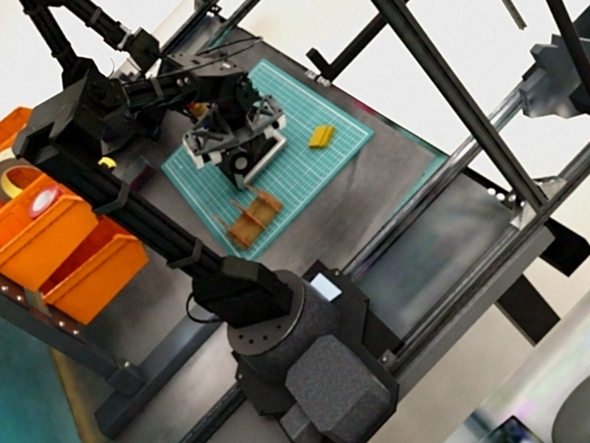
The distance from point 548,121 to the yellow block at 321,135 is 3.2 ft.
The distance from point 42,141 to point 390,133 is 1.9 ft.
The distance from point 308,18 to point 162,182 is 5.8 ft.
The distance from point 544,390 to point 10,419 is 2.6 ft.
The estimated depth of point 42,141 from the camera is 2.7 ft.
